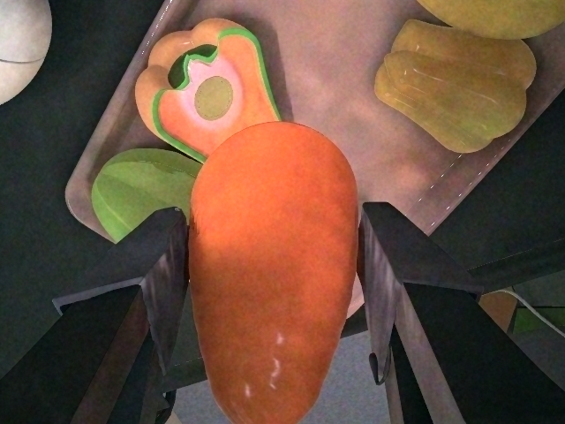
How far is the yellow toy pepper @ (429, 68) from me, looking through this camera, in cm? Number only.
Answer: 24
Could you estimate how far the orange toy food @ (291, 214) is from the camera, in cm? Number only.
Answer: 11
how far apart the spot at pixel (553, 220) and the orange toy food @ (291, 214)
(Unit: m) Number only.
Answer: 0.24
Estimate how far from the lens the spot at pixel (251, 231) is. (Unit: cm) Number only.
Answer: 11
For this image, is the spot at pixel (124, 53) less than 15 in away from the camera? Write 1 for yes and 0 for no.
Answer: 1
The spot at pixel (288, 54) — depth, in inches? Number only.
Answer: 10
